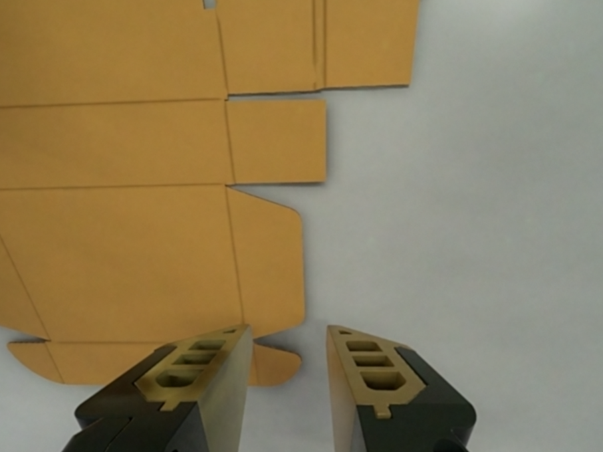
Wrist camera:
Q: Distance of the spot at pixel (492, 223) from the gripper fingertips? Tell me briefly.
A: 12.3cm, roughly.
Q: Distance of the spot at pixel (365, 28) from the gripper fingertips? Tell me briefly.
A: 13.3cm, roughly.
